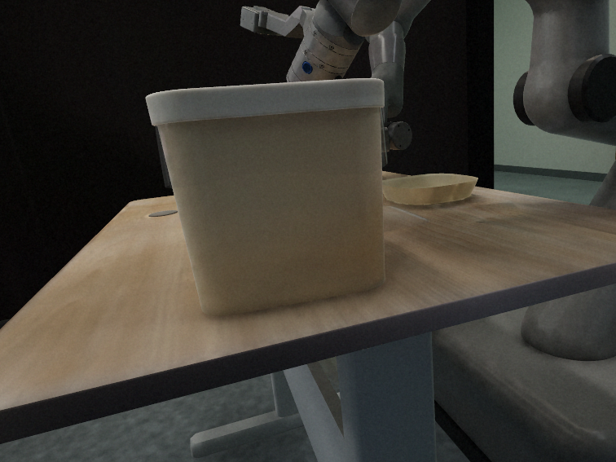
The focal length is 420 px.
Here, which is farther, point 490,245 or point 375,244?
point 490,245

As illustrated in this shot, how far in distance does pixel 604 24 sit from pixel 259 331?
28.23 inches

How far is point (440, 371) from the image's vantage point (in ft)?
2.915

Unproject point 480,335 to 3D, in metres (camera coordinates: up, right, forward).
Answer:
(-0.219, 0.362, 0.856)

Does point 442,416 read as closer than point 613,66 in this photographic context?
No

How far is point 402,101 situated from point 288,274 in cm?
73.0

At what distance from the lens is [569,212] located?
1.525 ft

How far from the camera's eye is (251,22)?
1.685ft

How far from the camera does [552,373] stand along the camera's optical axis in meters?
0.704

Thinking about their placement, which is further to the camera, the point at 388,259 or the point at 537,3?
the point at 537,3

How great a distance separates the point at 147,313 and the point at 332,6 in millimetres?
327

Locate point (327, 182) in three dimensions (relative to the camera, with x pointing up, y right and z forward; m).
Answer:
(0.033, 0.013, 0.281)

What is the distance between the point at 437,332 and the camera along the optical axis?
903 mm

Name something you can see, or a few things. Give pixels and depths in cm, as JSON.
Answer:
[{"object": "cream bin", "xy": [294, 254], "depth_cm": 29.0}, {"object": "cream perforated strainer tray", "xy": [433, 185], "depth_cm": 68.7}, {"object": "cream container", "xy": [345, 134], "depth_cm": 27.2}]

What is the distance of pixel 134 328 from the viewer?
11.49 inches

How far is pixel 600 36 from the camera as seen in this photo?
0.618 metres

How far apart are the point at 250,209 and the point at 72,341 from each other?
14.3 cm

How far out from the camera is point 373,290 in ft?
1.010
